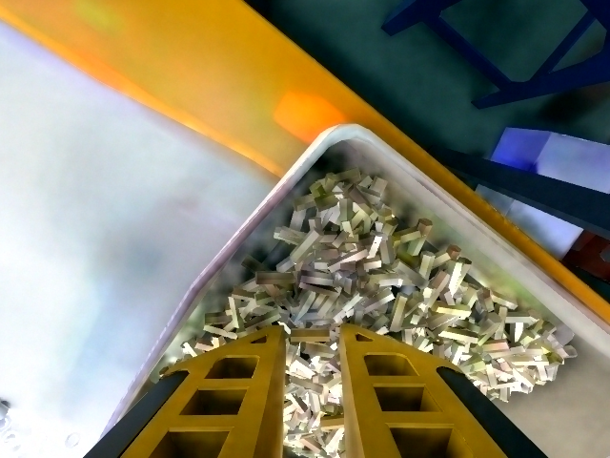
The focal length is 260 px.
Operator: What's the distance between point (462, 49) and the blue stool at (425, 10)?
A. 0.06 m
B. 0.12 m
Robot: B. 0.12 m
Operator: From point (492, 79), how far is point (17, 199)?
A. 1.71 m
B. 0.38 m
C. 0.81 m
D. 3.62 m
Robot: C. 0.81 m
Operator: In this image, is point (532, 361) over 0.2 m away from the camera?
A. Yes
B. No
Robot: B. No
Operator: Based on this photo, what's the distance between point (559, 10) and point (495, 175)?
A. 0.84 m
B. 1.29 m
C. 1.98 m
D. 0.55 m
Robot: D. 0.55 m
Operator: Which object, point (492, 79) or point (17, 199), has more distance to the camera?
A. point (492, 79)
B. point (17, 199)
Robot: A. point (492, 79)
